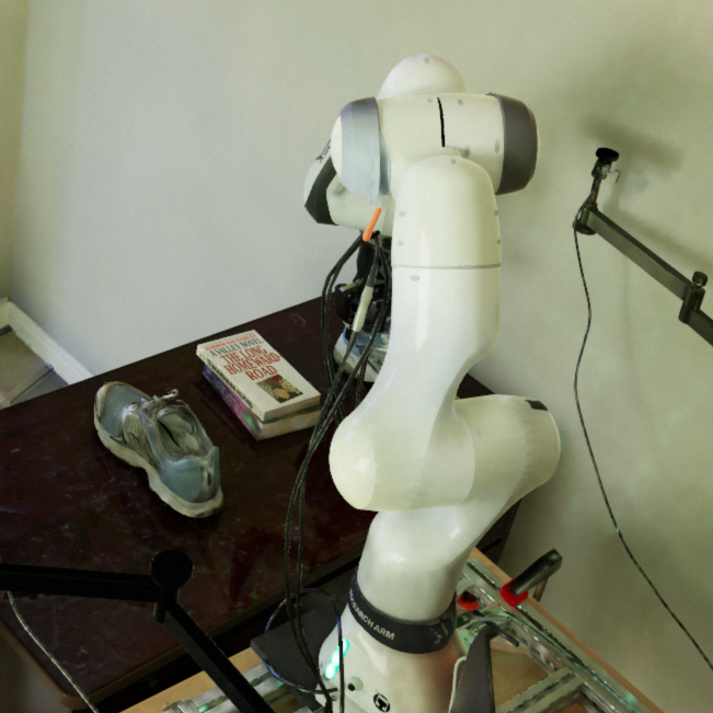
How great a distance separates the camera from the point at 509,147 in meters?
1.296

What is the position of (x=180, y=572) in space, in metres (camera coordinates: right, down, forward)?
(-0.167, 0.204, 1.183)

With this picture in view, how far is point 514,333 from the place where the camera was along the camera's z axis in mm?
2039

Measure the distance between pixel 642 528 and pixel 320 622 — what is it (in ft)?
2.180

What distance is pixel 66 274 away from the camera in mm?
2960

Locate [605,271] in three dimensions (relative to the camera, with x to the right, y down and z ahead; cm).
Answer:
(37.1, -12.7, 187.9)

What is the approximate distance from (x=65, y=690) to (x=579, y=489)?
948mm

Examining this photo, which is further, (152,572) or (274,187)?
(274,187)

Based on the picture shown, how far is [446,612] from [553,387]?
70.4 cm

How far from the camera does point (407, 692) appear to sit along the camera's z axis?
1.367 metres

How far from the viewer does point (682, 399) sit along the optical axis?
184.7cm

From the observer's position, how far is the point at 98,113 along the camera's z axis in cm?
268.0

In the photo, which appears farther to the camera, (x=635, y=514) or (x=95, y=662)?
(x=635, y=514)

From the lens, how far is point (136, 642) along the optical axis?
148.0 centimetres

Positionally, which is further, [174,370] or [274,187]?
[274,187]

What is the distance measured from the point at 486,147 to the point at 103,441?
736 mm

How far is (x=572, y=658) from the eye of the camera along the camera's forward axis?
5.066 feet
